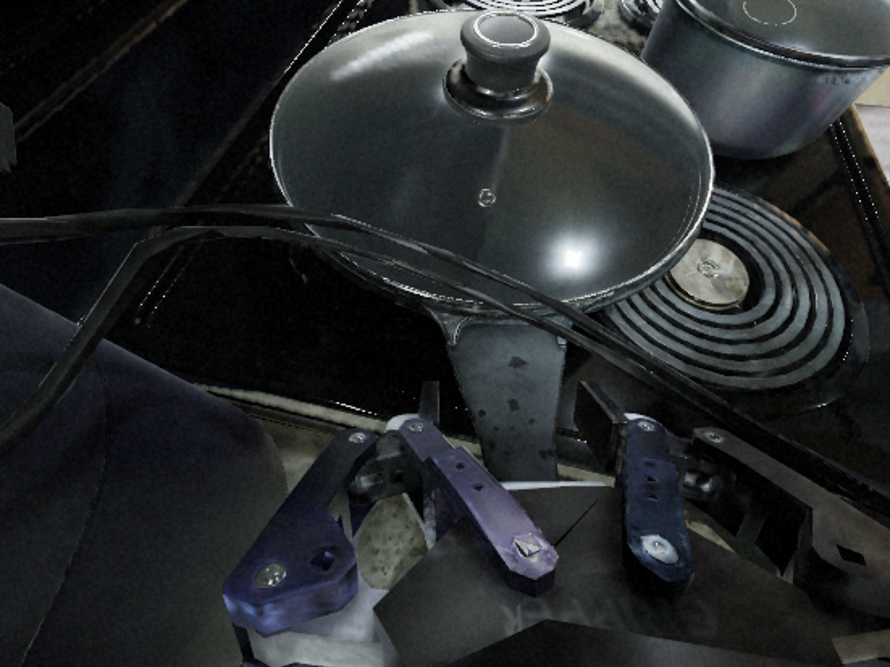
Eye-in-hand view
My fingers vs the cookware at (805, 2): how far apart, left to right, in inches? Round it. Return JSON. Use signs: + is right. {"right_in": 9}
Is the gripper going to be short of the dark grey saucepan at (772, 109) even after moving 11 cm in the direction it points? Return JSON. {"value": true}
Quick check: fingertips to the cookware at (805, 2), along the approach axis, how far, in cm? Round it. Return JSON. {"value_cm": 18}
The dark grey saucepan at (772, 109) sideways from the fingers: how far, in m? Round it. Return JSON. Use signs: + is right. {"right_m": 0.23}
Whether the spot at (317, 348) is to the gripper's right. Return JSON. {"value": false}
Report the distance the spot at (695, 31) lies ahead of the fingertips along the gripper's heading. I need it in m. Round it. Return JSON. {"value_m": 0.20}
